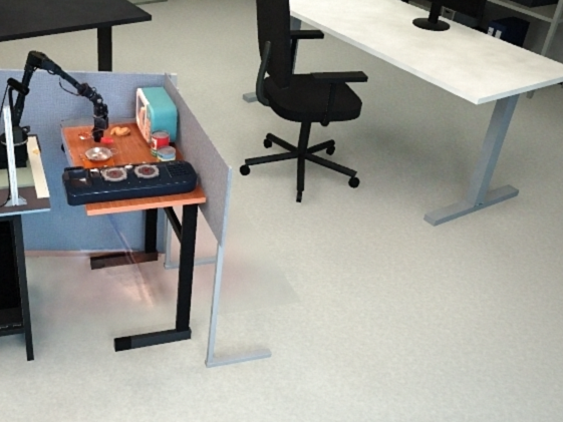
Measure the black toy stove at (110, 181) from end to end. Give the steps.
True size: about 45.5 cm
Opposite edges: (63, 187), (196, 172)
Size in the image = sqrt((196 - 63)^2 + (187 - 172)^2) = 134 px
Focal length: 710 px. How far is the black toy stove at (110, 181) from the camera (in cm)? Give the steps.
Distance = focal length * true size / size in the image = 710 * 45.5 / 134 = 241.1 cm
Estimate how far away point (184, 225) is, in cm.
246.8
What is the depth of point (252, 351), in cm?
272.1
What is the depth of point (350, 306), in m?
3.004
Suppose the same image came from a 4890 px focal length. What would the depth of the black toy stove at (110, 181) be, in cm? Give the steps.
Distance = focal length * true size / size in the image = 4890 * 45.5 / 134 = 1660.4 cm
